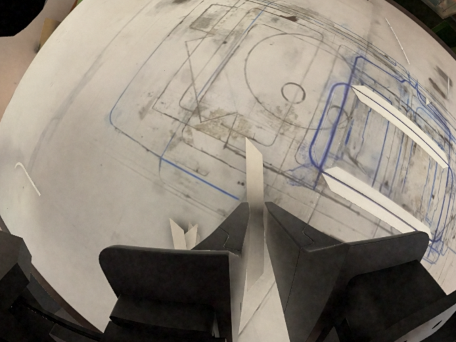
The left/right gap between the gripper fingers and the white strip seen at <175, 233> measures 2 in to the left.
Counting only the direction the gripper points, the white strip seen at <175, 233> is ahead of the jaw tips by 1 in.
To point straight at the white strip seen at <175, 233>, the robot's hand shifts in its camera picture down.
